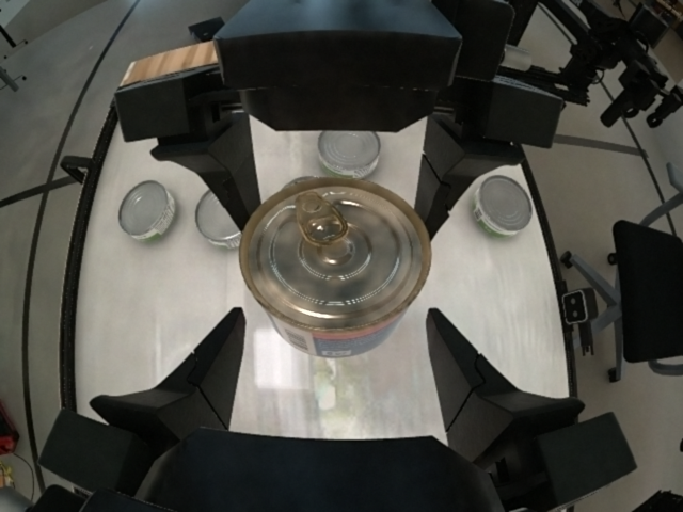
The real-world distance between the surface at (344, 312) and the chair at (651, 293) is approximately 121 centimeters.
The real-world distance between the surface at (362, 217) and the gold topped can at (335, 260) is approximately 3 centimeters.
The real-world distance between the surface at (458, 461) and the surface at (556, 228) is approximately 164 centimeters.
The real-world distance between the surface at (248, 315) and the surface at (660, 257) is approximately 134 centimeters.
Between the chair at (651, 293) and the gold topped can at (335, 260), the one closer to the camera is the gold topped can.
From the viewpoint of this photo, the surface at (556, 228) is 129 centimeters away.
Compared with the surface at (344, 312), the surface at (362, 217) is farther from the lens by 3 centimeters.
